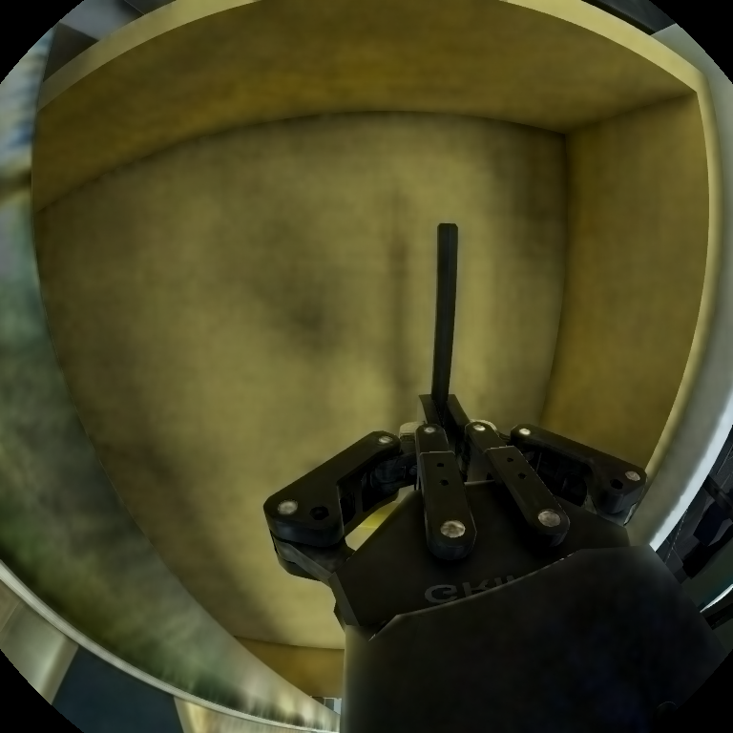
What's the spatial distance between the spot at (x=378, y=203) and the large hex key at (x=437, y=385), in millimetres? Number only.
95

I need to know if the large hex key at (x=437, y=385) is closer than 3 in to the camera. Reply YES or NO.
NO

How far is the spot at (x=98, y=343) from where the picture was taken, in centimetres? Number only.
17.8

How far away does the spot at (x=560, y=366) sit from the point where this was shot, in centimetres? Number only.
17.1

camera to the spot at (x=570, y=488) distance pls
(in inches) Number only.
4.0

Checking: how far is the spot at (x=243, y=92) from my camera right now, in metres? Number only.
0.089

